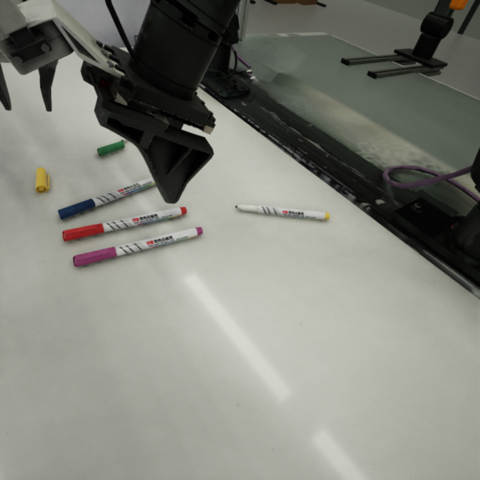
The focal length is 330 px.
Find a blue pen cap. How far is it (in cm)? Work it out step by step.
Pixel: (74, 209)
Endpoints: (59, 215), (93, 201)
Size in the image = √((93 − 59)² + (215 − 201)²) = 37 px
Physical size ≈ 4.1 cm
Depth = focal length × physical size ÷ size in the image = 330 × 4.1 ÷ 37 = 36.6 cm
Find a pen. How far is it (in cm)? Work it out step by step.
Pixel: (128, 250)
Endpoints: (116, 251), (202, 230)
Size in the image = √((202 − 116)² + (251 − 230)²) = 89 px
Physical size ≈ 9.9 cm
Depth = focal length × physical size ÷ size in the image = 330 × 9.9 ÷ 89 = 36.7 cm
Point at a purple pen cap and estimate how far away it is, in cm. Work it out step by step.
Pixel: (93, 256)
Endpoints: (73, 261), (115, 251)
Size in the image = √((115 − 73)² + (261 − 251)²) = 43 px
Physical size ≈ 4.3 cm
Depth = focal length × physical size ÷ size in the image = 330 × 4.3 ÷ 43 = 33.0 cm
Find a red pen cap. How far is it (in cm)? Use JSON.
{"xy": [86, 229], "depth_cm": 35.7}
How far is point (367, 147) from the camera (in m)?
0.613
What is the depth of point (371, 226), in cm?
46.3
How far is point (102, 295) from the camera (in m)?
0.319
